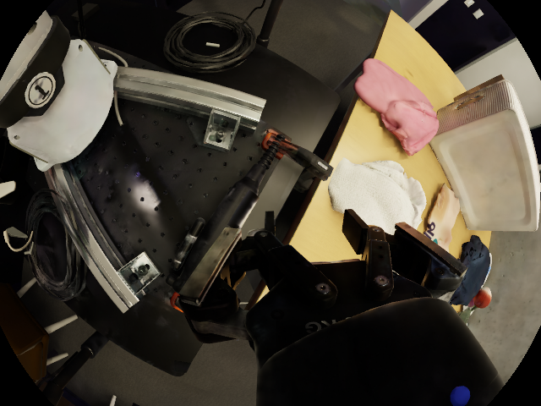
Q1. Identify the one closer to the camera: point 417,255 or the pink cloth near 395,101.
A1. The nearer one is point 417,255.

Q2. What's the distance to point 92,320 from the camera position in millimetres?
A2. Approximately 210 mm.

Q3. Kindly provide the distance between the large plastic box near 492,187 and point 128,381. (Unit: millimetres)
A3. That's roughly 2006 mm.

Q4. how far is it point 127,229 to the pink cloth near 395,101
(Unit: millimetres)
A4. That's roughly 534 mm.

